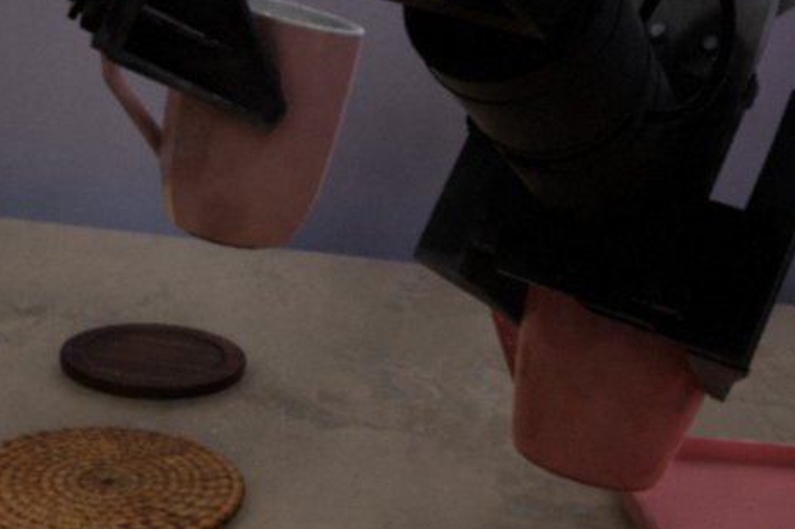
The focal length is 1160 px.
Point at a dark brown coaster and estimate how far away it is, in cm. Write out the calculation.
Location: (155, 367)
Edges: (59, 362), (246, 362)
Size in pixels = 246 - 59 = 187 px
True size: about 9.0 cm
Distance = focal length * true size / size in pixels = 1160 * 9.0 / 187 = 55.8 cm
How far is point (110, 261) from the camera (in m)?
0.752
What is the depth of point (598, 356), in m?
0.425
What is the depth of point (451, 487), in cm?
52.6
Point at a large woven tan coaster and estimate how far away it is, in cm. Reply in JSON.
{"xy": [72, 511], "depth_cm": 43.9}
